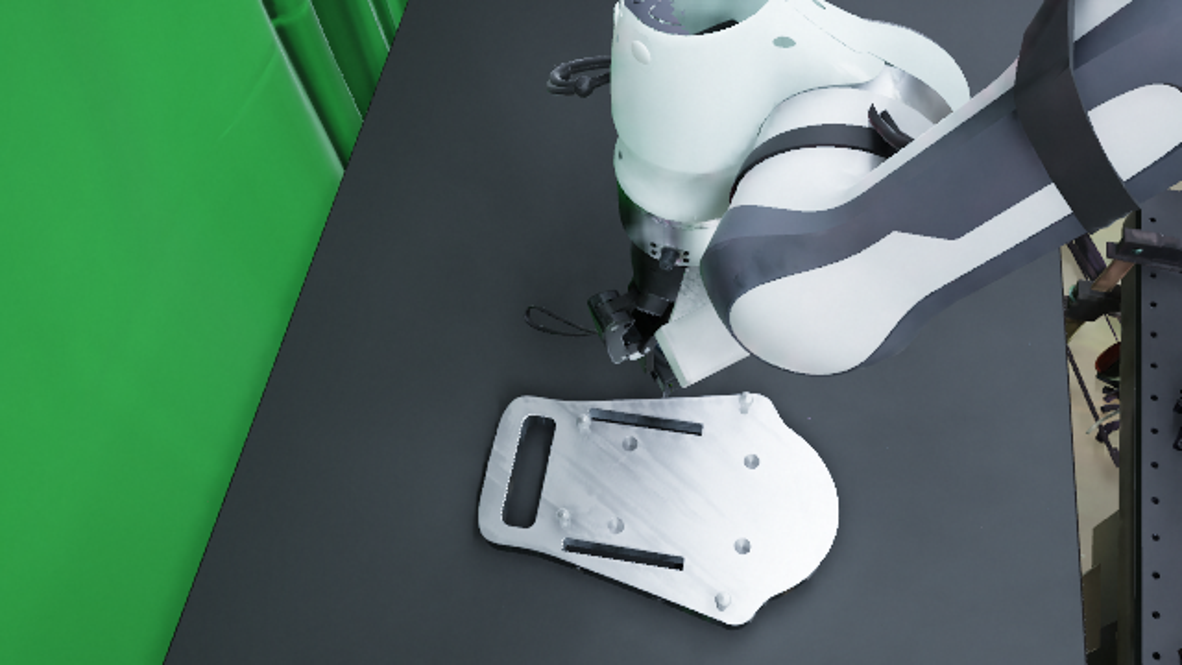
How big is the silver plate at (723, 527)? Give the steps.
Physical size ≈ 28.1 cm
Opposite edges: (498, 427), (832, 542)
Size in pixels = √((832 − 498)² + (542 − 427)²) = 353 px
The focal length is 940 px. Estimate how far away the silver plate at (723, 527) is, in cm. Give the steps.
Distance = focal length × physical size / size in pixels = 940 × 28.1 / 353 = 74.8 cm
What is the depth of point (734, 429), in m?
0.770
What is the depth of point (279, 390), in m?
0.837
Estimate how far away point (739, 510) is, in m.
0.738
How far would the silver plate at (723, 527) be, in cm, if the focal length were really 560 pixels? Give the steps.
Distance = focal length × physical size / size in pixels = 560 × 28.1 / 353 = 44.6 cm
